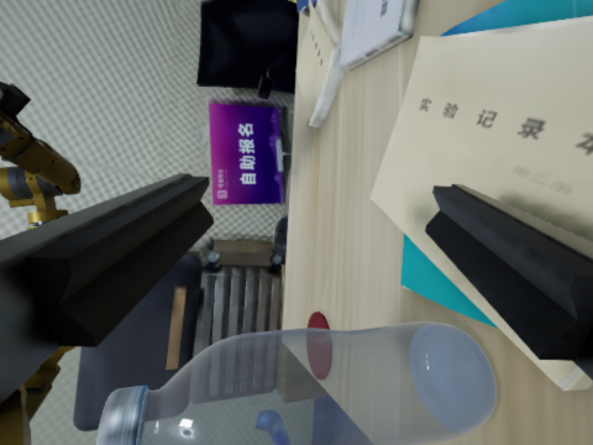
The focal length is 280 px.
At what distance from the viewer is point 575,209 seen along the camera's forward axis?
0.106 m

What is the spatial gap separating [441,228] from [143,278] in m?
0.100

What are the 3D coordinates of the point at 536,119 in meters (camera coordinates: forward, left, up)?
(0.124, -0.115, 0.049)

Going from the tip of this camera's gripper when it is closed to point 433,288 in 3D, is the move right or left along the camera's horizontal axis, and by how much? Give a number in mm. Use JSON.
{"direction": "right", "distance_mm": 90}

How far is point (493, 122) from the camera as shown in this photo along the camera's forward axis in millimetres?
145

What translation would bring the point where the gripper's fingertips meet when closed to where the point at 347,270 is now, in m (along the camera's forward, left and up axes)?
(0.225, -0.056, -0.075)

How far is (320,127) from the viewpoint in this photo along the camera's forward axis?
48.8 centimetres

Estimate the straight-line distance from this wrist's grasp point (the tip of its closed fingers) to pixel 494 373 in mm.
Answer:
162

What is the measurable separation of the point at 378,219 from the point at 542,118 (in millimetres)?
187

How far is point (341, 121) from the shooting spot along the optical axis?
412mm

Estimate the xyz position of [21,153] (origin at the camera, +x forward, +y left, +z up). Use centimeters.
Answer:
(41.0, 36.3, 9.2)

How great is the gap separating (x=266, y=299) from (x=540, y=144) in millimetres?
1275

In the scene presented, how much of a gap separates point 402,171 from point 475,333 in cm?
12.9

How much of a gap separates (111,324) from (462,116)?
196 mm

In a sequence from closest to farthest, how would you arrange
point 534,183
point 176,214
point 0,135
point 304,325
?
point 176,214 < point 534,183 < point 0,135 < point 304,325

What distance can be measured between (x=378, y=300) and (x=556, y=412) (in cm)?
16.2

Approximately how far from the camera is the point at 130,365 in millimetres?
1133

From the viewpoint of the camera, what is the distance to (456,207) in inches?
3.52

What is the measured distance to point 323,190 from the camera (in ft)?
1.497

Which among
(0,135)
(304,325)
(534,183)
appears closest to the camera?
(534,183)

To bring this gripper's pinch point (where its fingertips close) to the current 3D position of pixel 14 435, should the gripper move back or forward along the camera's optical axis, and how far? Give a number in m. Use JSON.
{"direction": "back", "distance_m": 0.085}

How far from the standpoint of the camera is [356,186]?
35.4cm

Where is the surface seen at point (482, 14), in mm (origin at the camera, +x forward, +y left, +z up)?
(174, -123, 137)

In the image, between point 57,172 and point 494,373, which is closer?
point 494,373

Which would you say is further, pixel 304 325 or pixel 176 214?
pixel 304 325

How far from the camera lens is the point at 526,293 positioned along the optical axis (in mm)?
61

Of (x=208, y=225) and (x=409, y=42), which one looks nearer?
(x=208, y=225)
